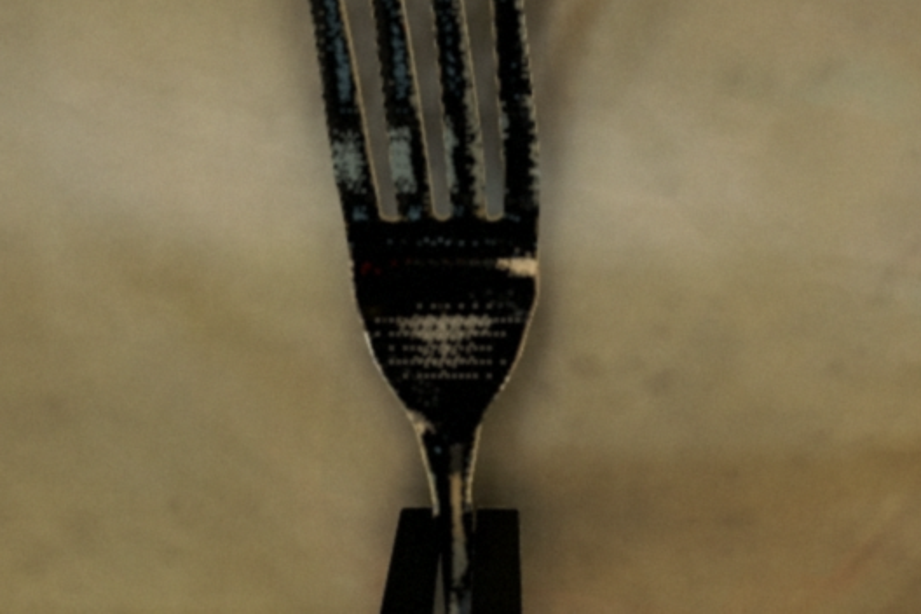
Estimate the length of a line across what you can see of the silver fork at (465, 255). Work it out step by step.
True size ≈ 2.5 cm
Edges: (349, 268), (538, 247)
Size in the image = √((538 − 349)² + (268 − 247)²) = 190 px
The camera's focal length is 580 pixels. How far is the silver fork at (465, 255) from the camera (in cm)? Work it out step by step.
Distance from the camera = focal length × true size ÷ size in the image = 580 × 2.5 ÷ 190 = 7.6 cm
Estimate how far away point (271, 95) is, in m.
0.071
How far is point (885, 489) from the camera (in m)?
0.100
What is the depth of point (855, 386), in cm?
9.1
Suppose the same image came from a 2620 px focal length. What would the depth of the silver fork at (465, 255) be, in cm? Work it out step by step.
Distance from the camera = focal length × true size ÷ size in the image = 2620 × 2.5 ÷ 190 = 34.5 cm
